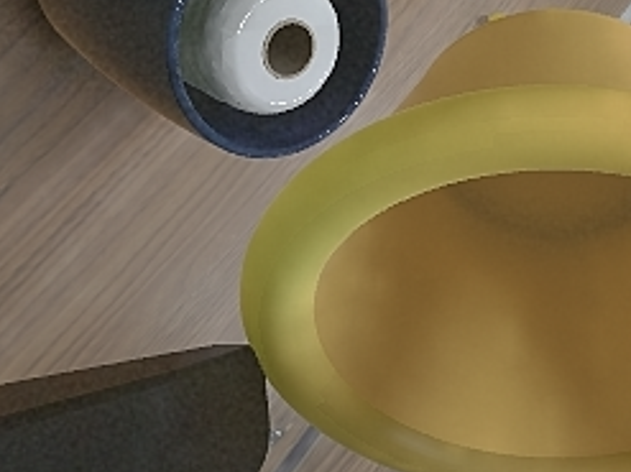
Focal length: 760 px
measured depth of the dark blue cup @ 113,8: 250 mm
measured depth of point 343,24: 291 mm
measured depth of the small yellow stacking cup @ 440,315: 88 mm
measured depth of point 146,284: 401 mm
measured depth of point 576,59: 59 mm
measured depth of point 535,320: 89 mm
closest to lens, point 499,54 or point 49,327: Point 499,54
Distance (the small yellow stacking cup @ 440,315, the dark blue cup @ 113,8): 193 mm
